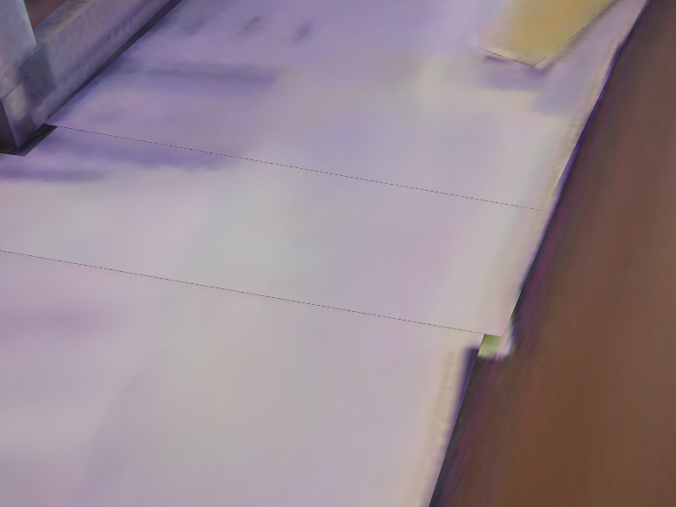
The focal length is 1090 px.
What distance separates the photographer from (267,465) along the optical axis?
299 millimetres

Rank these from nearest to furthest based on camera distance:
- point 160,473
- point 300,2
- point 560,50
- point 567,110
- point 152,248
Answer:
point 160,473 → point 152,248 → point 567,110 → point 560,50 → point 300,2

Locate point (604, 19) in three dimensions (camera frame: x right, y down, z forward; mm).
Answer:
(119, -105, 486)

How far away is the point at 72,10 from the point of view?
48.2cm

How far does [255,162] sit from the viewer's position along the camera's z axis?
421 mm

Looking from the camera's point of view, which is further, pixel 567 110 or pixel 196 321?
pixel 567 110

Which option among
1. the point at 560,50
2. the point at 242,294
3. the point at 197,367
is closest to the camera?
the point at 197,367

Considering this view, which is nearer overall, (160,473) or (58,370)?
(160,473)

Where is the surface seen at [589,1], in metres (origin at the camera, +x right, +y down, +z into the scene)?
(0.116, -0.117, 0.502)

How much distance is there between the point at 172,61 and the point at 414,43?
109 millimetres

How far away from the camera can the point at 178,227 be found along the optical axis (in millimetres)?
392

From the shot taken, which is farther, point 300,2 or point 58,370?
point 300,2

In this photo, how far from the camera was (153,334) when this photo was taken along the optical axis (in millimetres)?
347

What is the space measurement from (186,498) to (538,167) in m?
0.184

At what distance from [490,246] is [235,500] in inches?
5.04

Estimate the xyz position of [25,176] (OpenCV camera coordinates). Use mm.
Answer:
(-123, -30, 430)

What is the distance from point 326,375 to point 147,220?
4.30 inches

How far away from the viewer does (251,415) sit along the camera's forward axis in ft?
1.033

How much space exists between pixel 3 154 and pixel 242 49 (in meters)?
0.119

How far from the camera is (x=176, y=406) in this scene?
321 mm

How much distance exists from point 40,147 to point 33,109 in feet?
0.063

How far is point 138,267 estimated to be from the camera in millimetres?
376

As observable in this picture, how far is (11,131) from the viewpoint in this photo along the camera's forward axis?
443mm
